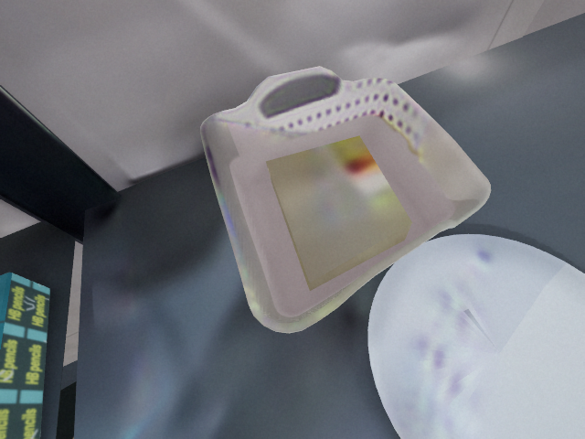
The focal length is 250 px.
What depth would a depth sensor at the camera report for pixel (555,329)? Measure in m. Answer in JSON.
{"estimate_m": 0.176}
does pixel (408,154) sit further than 0.59 m away from the lens
Answer in JSON.
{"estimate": false}
I wonder if pixel (426,228) is further away from the camera than pixel (482,360). Answer in JSON.
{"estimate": true}
Need to know the nearer one: pixel (417,294) or pixel (287,165). Answer in JSON.
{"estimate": "pixel (417,294)"}
